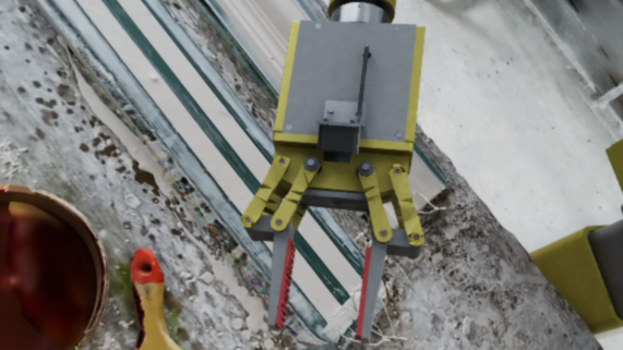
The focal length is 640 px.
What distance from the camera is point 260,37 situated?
0.863 m

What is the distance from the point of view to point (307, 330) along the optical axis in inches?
27.74

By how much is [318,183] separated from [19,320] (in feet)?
1.147

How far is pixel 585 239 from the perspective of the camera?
91.9cm

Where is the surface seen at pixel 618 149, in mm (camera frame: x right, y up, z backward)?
(388, 30, -866)

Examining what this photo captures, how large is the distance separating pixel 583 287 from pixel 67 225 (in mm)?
693

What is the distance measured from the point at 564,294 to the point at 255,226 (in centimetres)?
67.8

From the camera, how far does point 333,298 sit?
0.735 m

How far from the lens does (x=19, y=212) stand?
0.618 metres

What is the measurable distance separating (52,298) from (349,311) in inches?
12.92

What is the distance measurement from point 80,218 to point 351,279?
1.053 ft

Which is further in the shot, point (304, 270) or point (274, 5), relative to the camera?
point (274, 5)

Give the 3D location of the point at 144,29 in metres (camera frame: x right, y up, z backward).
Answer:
(-0.206, 0.177, -0.785)

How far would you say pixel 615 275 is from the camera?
34.87 inches

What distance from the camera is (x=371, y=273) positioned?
396 mm

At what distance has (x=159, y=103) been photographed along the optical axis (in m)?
0.748

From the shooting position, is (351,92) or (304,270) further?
(304,270)

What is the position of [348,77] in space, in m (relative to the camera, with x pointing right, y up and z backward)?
(0.023, 0.064, -0.439)

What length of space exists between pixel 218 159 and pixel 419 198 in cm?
27.6

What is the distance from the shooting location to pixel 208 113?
2.537 feet

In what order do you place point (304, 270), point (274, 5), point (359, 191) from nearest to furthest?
point (359, 191) → point (304, 270) → point (274, 5)

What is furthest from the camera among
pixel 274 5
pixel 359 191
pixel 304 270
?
pixel 274 5
